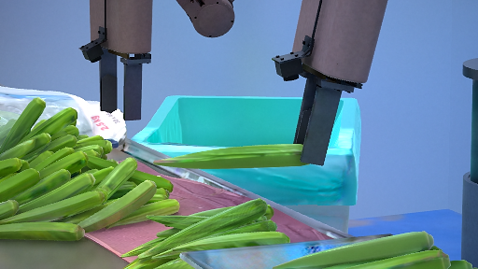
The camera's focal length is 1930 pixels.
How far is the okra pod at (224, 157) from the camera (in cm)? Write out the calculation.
Physical span: about 15.5 cm
Endpoints: (157, 160), (301, 154)
Apparent span = sqrt((301 - 157)^2 + (160 - 154)^2) = 144 px
Distance = focal length * physical span / apparent span = 1930 * 15.5 / 144 = 207.7 cm
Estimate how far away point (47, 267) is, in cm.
233.1
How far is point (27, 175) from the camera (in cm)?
253.6
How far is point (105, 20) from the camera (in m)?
2.772
